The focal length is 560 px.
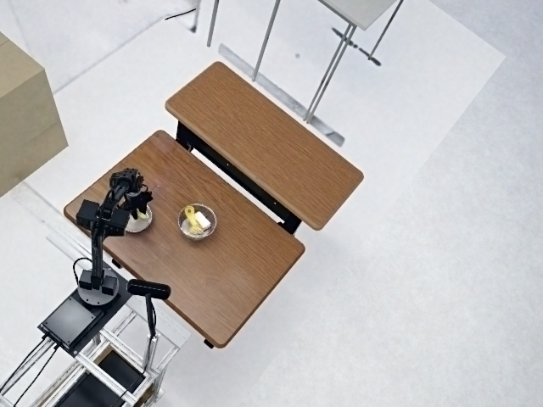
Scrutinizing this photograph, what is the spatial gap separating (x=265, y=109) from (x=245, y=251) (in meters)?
0.452

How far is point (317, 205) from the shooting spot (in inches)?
64.87

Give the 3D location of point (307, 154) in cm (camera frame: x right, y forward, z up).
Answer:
(11.1, 172.2, 15.0)

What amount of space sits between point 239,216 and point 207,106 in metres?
0.353

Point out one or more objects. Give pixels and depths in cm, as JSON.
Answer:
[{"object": "round open container", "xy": [184, 220], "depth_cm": 167.0}, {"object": "yellow brush", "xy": [199, 230], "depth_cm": 164.5}]

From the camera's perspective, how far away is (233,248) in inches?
65.70

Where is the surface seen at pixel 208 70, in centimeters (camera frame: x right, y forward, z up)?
(-20.1, 178.0, 42.3)

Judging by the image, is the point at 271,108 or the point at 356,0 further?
the point at 356,0

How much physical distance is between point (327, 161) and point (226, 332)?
59.9 cm

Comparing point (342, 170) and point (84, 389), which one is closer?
point (84, 389)

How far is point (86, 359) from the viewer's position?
4.611ft

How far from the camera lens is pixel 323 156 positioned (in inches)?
68.22

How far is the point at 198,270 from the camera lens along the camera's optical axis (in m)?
1.613

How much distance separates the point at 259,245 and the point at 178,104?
49.2 centimetres

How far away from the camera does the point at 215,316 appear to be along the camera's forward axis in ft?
5.130

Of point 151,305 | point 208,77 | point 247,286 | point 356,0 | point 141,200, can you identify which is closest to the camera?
point 151,305

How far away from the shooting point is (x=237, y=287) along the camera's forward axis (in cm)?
161.7

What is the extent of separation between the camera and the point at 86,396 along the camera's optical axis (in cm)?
154.2
